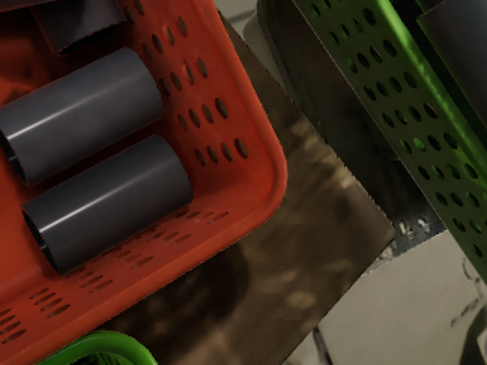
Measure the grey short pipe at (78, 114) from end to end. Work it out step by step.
Physical size: about 6.4 cm
Edge pixels: (4, 152), (153, 78)
Size in the image = sqrt((153 - 4)^2 + (152 - 78)^2) = 166 px
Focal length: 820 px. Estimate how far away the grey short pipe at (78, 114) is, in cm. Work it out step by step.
Depth = focal length * physical size / size in the image = 820 * 6.4 / 166 = 31.6 cm
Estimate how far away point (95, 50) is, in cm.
32.7
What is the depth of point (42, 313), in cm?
25.7
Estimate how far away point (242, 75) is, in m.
0.255
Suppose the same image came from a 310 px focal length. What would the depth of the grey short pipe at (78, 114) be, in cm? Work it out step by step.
Depth = focal length * physical size / size in the image = 310 * 6.4 / 166 = 12.0 cm
